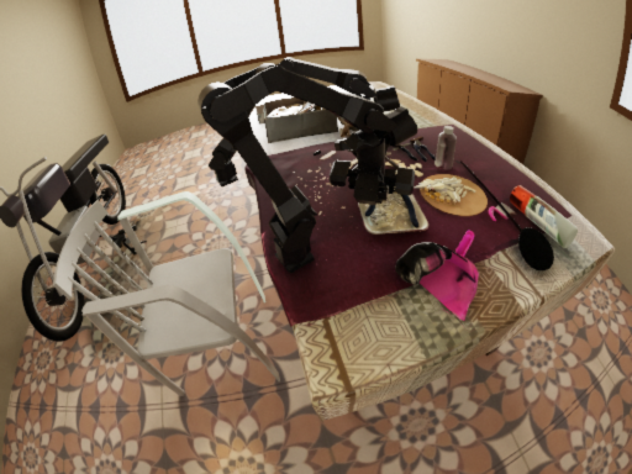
Input: Given the clear bottle at 444,143 and the white foam tray at 369,227, return the one farther from the camera.
Output: the clear bottle
Input: Given the pink dustpan at 447,279 and the white chair at 183,296, return the one farther from the camera.
Output: the white chair
Input: Given the spot at 256,131 and the spot at 225,300, return the one farther from the camera.
Output: the spot at 256,131
Input: Given the spot at 53,175 and the spot at 342,306, return the one farther from the camera.
Output: the spot at 53,175
Input: Given the spot at 315,145 and the spot at 496,195, return the one farther from the camera.
Output: the spot at 315,145
Input: dist the pink dustpan at 447,279 to the white chair at 183,296? A rough figure will do.
Output: 0.64 meters
